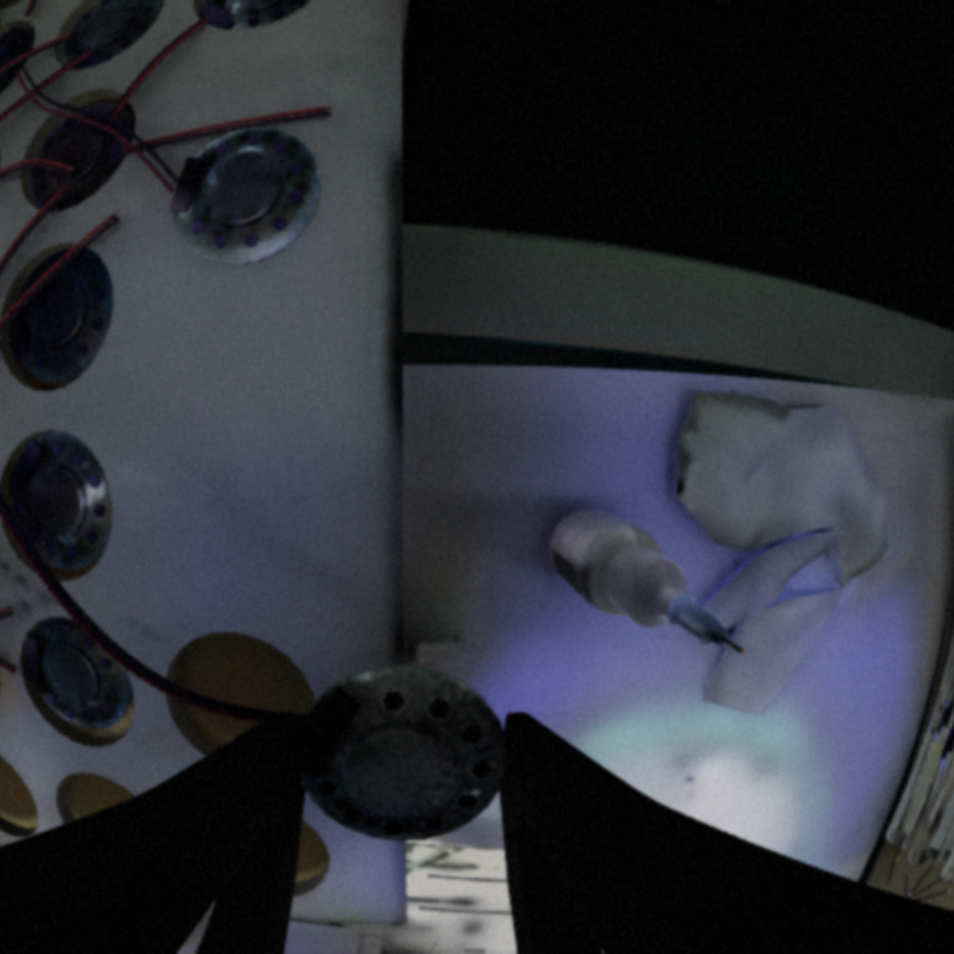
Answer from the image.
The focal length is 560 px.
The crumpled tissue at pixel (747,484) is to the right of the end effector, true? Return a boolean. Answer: true
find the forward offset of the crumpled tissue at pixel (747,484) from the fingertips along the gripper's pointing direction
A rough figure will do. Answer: 5 in or so.
